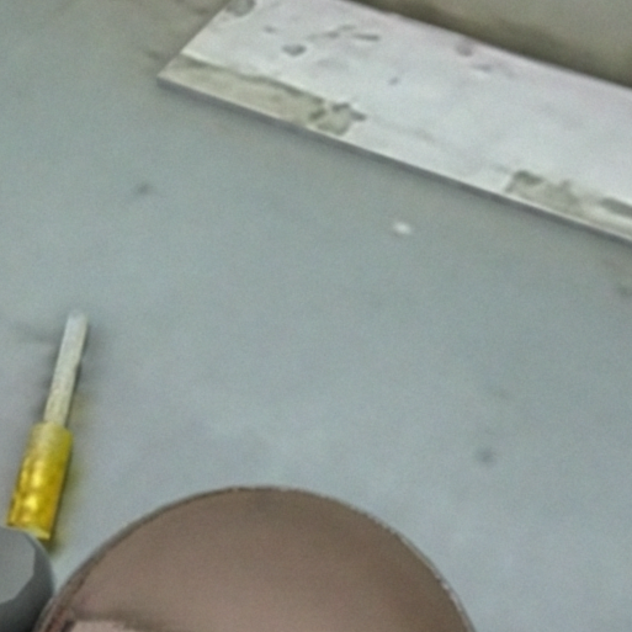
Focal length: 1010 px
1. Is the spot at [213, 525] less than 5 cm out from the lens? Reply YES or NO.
NO
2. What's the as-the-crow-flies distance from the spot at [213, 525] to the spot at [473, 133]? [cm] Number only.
38.2
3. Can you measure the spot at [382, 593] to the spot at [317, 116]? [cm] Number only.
38.8
